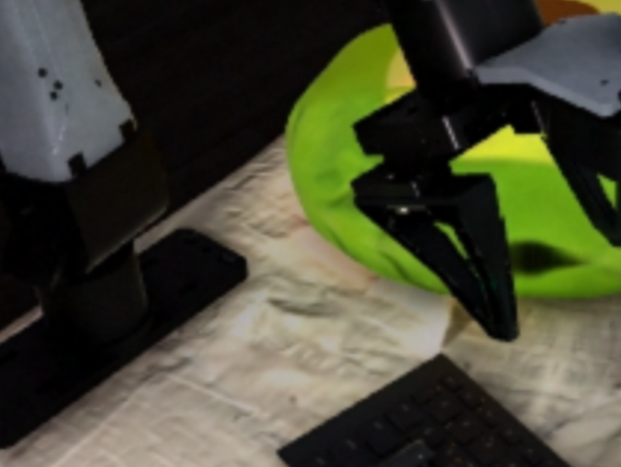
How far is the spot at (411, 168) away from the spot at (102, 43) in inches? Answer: 67.6
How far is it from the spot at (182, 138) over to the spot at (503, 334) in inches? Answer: 55.5
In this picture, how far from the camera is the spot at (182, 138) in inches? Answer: 73.8
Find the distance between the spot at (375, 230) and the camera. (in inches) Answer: 31.3
